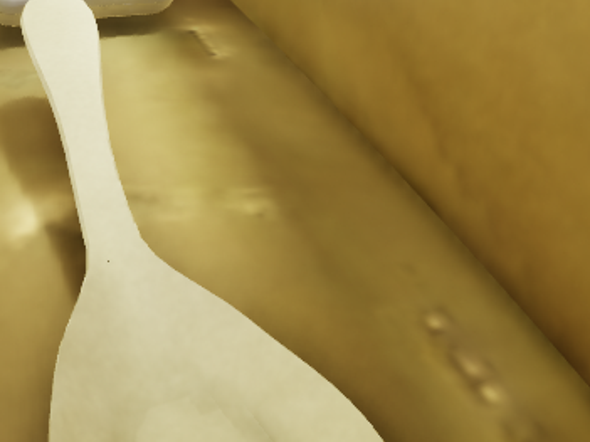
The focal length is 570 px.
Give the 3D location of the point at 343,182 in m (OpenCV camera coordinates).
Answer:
(0.010, -0.008, 0.116)

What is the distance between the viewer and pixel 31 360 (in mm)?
70

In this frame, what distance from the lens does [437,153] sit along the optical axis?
0.109 metres

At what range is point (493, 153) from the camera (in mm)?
94

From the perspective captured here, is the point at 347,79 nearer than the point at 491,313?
No

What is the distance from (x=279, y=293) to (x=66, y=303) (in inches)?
1.29

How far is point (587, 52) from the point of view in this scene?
73mm

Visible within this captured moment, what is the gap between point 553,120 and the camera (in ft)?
0.265

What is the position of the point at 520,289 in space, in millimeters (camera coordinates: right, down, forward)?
(38, 12, 92)

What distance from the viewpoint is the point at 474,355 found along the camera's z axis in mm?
82

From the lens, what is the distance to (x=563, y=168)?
0.263 ft

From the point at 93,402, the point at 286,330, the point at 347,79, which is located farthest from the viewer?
the point at 347,79

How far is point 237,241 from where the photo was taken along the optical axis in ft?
0.317

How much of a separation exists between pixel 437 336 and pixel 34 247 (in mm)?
67

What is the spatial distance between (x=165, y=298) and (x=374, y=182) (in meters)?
0.058

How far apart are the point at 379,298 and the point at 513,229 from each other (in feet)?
0.086

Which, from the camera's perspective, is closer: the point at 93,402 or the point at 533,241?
the point at 93,402
